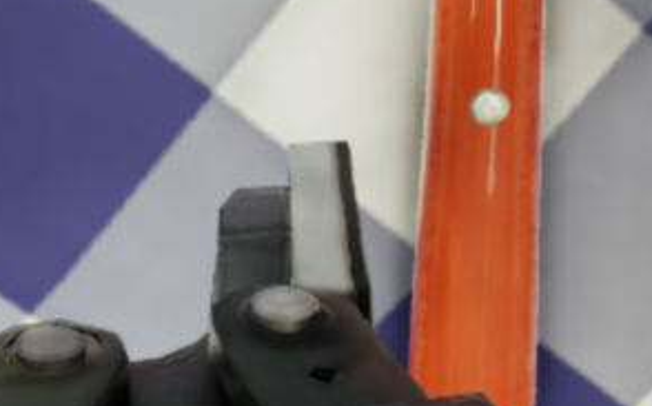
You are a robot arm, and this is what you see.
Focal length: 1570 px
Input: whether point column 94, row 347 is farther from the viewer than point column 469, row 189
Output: No.
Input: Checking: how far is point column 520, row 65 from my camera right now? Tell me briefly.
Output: Roughly 0.199 m from the viewpoint.
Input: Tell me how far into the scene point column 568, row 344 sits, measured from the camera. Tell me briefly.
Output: 0.228 m or so.
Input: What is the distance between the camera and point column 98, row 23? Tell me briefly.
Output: Somewhere near 0.205 m.
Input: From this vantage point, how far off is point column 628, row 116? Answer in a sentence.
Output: It's about 0.215 m away.
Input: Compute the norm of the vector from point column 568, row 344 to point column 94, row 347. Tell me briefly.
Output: Estimated: 0.122 m.
